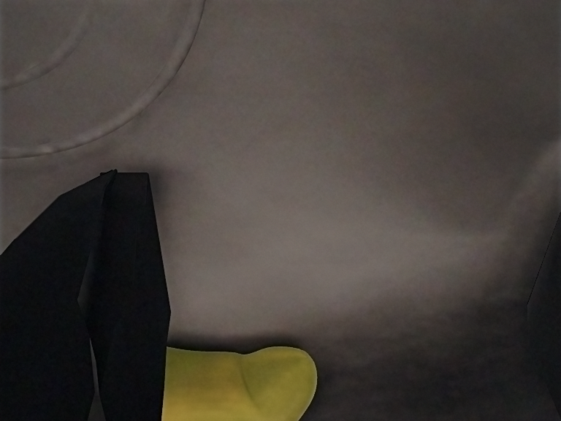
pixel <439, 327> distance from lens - 114 millimetres
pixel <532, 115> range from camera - 76 millimetres
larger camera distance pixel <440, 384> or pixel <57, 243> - pixel <440, 384>
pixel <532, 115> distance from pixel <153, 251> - 50 millimetres
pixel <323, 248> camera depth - 97 millimetres
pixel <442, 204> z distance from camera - 89 millimetres
